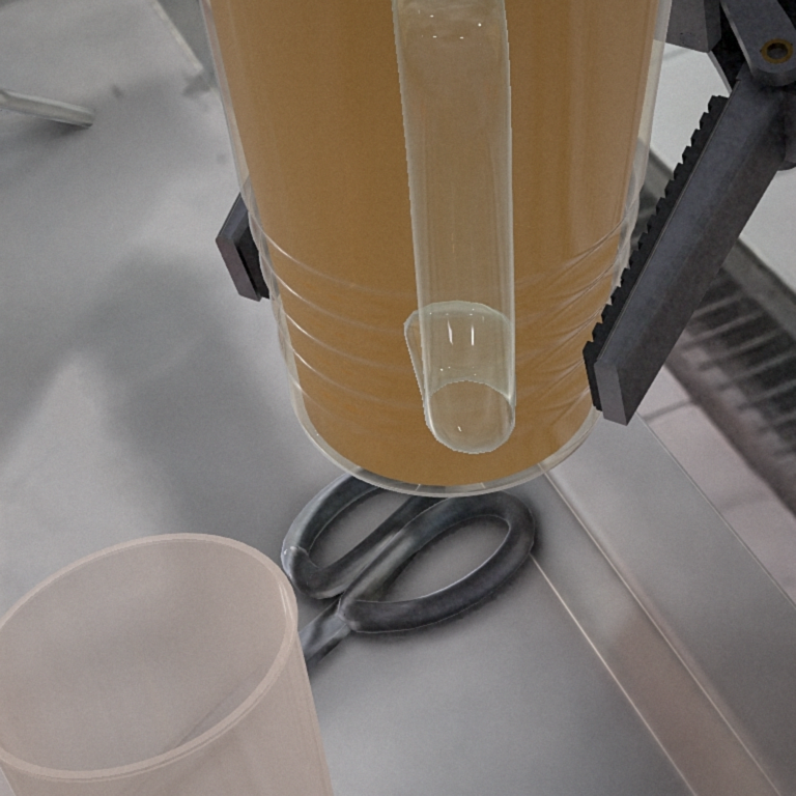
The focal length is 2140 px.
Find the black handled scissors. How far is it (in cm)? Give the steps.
Location: (356, 610)
Edges: (293, 585), (519, 498)
Span in the image = √((519 - 293)² + (585 - 498)²) = 242 px
True span ≈ 8.2 cm
Depth = focal length × true span / span in the image = 2140 × 8.2 / 242 = 72.5 cm
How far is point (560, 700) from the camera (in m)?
0.666
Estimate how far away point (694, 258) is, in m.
0.398
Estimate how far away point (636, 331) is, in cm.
38.6
